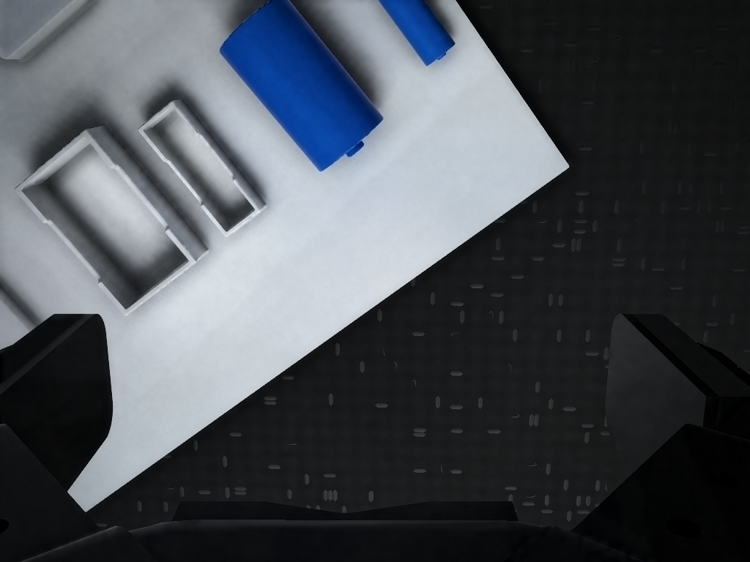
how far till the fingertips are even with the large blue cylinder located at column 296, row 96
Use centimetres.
approximately 15.8 centimeters
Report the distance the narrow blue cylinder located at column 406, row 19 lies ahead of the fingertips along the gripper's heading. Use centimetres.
approximately 17.6 centimeters
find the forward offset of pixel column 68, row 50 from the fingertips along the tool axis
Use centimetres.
approximately 19.2 centimeters
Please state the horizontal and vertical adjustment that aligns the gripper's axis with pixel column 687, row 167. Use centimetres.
13.3 centimeters right / 1.0 centimeters up
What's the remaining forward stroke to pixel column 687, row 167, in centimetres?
approximately 19.5 centimeters
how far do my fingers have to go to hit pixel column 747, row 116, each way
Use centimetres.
15.5 centimeters right / 3.1 centimeters up / 19.4 centimeters forward
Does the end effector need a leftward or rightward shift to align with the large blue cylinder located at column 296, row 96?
left
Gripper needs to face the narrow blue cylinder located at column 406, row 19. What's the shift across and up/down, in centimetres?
1.5 centimeters right / 6.8 centimeters up
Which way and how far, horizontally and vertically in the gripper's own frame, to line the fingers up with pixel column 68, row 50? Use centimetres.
12.0 centimeters left / 5.7 centimeters up
